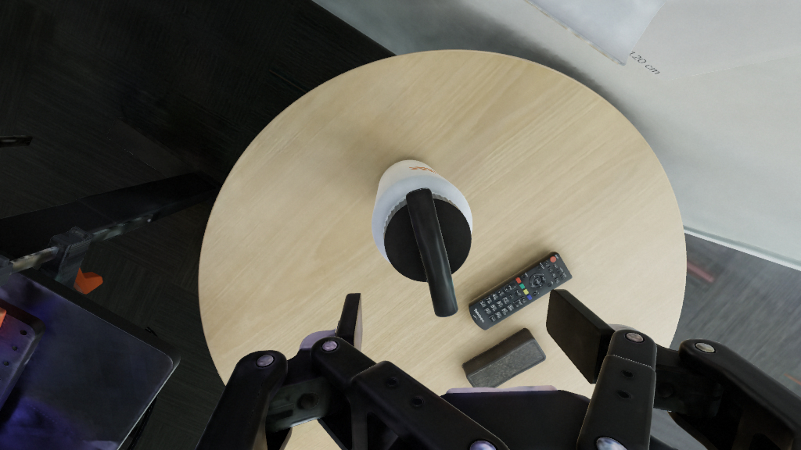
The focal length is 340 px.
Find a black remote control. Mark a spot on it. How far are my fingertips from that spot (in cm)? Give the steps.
Where the fingertips would meet: at (450, 297), depth ≈ 16.9 cm
Black remote control: at (500, 308), depth ≈ 51.8 cm
Forward = object depth - fingertip depth = 51.8 - 16.9 = 34.9 cm
Right of the fingertips ≈ 12.6 cm
Down from the fingertips ≈ 9.0 cm
Distance = √(forward² + right² + down²) = √(34.9² + 12.6² + 9.0²) = 38.2 cm
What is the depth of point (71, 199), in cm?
113.3
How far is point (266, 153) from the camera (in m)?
0.473
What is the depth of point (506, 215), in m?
0.507
